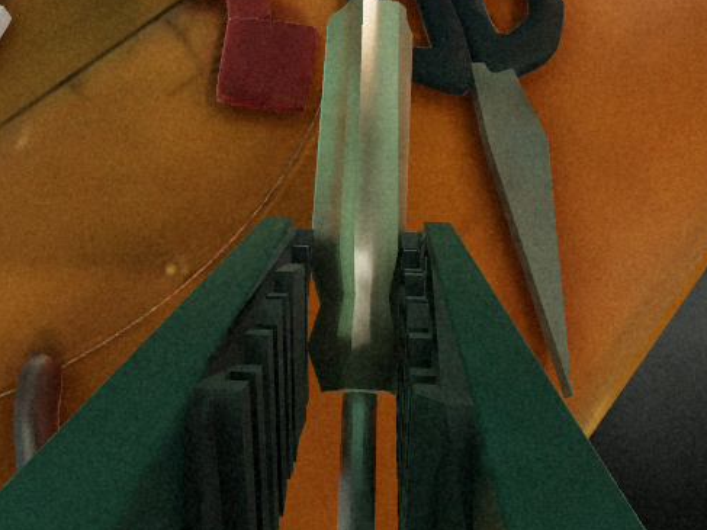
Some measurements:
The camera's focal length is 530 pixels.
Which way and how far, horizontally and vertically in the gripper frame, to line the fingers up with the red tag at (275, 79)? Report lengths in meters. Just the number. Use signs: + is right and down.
(-0.027, -0.029)
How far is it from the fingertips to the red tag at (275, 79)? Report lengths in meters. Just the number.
0.097
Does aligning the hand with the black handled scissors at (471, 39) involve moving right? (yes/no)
yes
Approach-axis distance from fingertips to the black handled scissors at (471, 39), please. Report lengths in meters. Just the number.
0.098
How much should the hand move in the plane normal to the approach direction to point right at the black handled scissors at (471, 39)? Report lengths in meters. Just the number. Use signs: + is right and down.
(0.031, -0.040)
